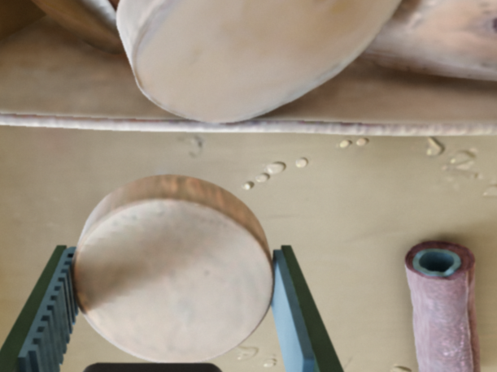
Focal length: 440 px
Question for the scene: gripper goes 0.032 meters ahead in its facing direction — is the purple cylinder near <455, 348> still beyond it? Yep.
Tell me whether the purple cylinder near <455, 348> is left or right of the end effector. Right.
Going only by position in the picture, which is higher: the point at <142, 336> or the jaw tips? The jaw tips.
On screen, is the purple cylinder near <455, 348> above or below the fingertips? Below.
